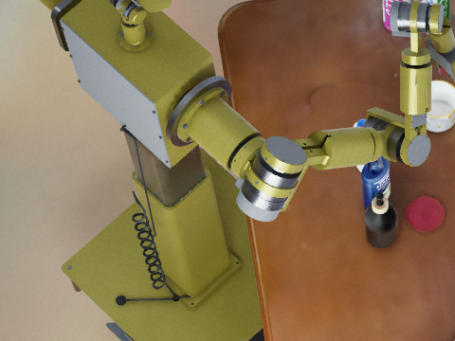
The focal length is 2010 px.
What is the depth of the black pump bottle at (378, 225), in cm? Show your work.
True size ≈ 7.4 cm
Edge pixels: (364, 226), (397, 225)
Size in the image = sqrt((397 - 364)^2 + (226 - 225)^2) = 33 px
Depth = focal length * true size / size in the image = 2010 * 7.4 / 33 = 450.7 cm
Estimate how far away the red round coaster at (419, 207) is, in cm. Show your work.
True size ≈ 9.1 cm
Edge pixels: (405, 214), (444, 214)
Size in the image = 444 - 405 = 39 px
Depth = focal length * true size / size in the image = 2010 * 9.1 / 39 = 469.0 cm
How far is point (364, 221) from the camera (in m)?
4.619
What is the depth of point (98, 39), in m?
4.185
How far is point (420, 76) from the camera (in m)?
4.180
